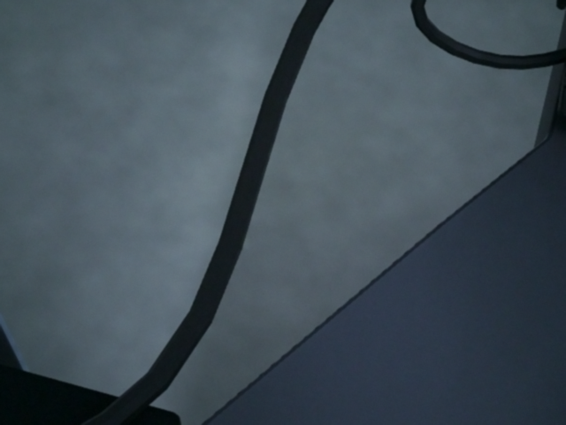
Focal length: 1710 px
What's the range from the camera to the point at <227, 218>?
48.8 centimeters
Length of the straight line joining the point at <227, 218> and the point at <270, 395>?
5.9 centimeters
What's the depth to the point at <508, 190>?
50.2 centimeters
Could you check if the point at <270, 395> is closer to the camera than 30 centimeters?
No
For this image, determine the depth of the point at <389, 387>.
46.2 centimeters
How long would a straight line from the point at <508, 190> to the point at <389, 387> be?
7.7 centimeters
